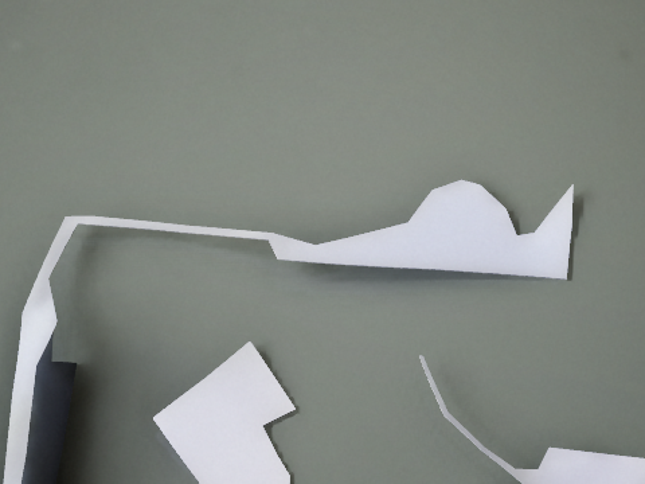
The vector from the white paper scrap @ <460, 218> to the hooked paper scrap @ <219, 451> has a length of 6.2 centimetres.
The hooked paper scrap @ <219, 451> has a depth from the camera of 34.6 centimetres.
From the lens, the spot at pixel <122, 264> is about 36.6 centimetres away.
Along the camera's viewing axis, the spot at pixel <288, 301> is 36.3 centimetres out.
